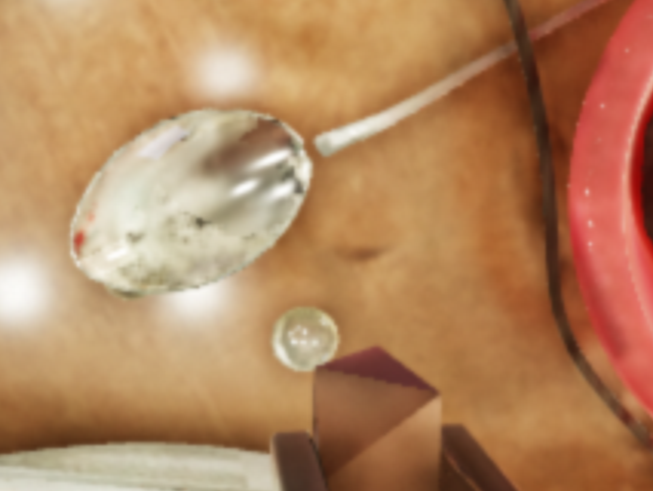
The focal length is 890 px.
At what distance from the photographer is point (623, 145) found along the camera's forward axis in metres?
0.205

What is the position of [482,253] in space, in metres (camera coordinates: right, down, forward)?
(0.042, 0.002, 0.258)

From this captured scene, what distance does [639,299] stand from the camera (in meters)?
0.215

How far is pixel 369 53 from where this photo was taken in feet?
0.795

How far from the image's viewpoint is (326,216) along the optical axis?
0.249 m

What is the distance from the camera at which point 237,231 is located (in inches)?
9.46

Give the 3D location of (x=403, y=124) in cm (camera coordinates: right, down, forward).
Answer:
(1.9, -3.3, 24.7)

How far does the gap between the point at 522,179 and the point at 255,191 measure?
2.91 inches

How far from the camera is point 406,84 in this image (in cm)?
24.5

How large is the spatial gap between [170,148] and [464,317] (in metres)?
0.097

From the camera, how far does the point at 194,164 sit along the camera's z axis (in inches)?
9.27

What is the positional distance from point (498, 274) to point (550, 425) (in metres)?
0.049

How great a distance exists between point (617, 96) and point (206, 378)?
0.423 ft

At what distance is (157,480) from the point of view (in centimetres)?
23.1
